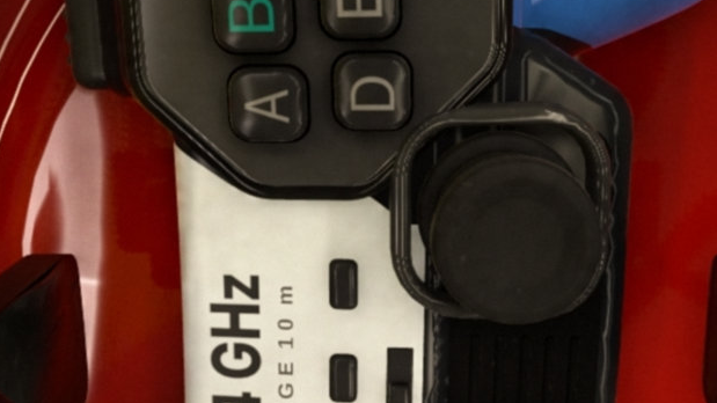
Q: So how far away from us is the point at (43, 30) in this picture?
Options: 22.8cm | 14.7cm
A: 14.7cm
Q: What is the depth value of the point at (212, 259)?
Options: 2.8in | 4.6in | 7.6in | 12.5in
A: 4.6in
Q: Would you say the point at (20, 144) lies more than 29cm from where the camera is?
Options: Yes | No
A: No
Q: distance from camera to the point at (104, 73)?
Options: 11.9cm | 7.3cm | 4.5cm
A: 11.9cm
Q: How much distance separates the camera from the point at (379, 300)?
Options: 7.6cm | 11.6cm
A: 11.6cm
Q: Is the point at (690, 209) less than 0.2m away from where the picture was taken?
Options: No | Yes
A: Yes
